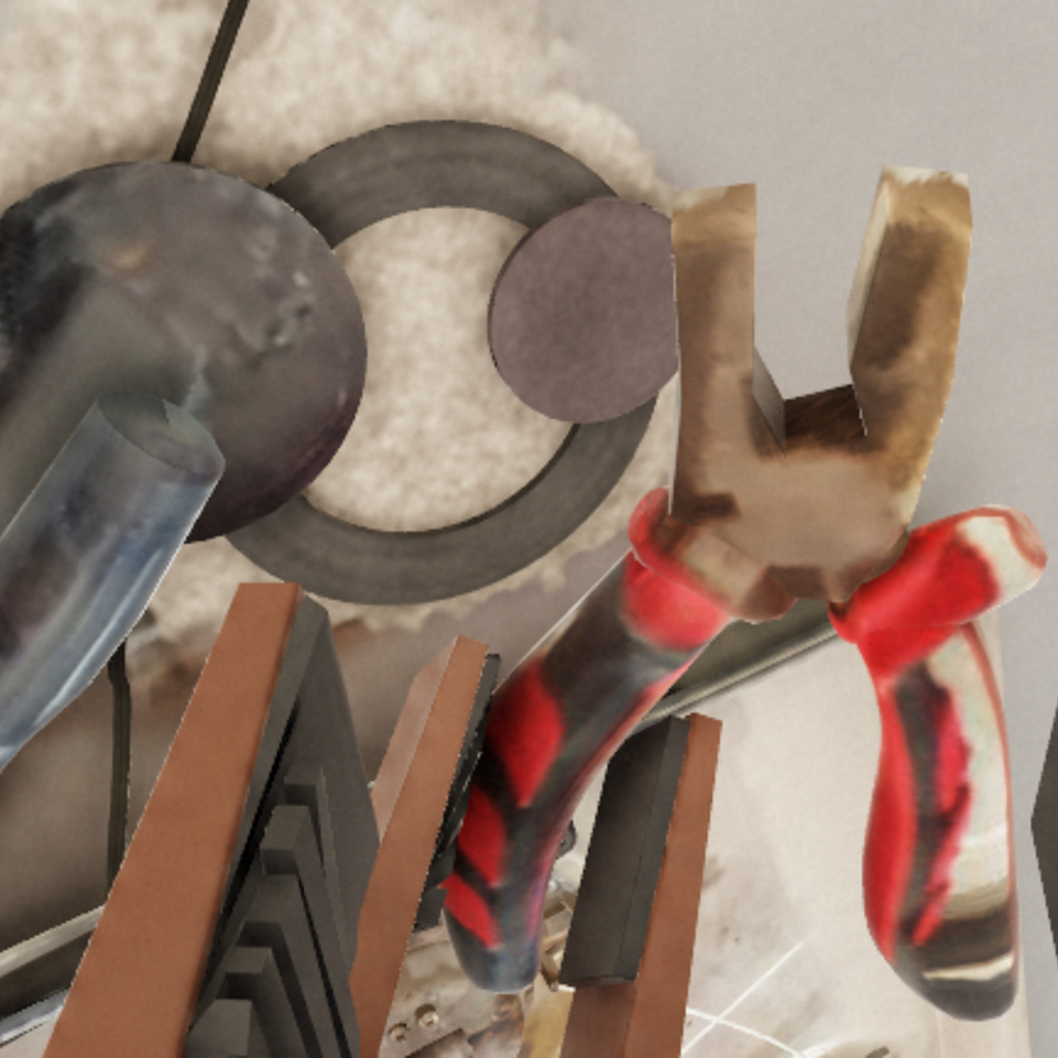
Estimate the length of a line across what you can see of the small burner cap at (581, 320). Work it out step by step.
Actual size ~ 5.7 cm
Edge pixels: (575, 203), (587, 423)
Apparent size = sqrt((587 - 575)**2 + (423 - 203)**2) = 220 px
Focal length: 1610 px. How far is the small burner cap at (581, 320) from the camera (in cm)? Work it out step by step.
Distance = focal length * actual size / apparent size = 1610 * 5.7 / 220 = 41.7 cm
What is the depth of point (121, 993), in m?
0.087
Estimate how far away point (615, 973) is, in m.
0.206
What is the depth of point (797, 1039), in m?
0.557
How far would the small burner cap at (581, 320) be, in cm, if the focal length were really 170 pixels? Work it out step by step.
Distance = focal length * actual size / apparent size = 170 * 5.7 / 220 = 4.4 cm
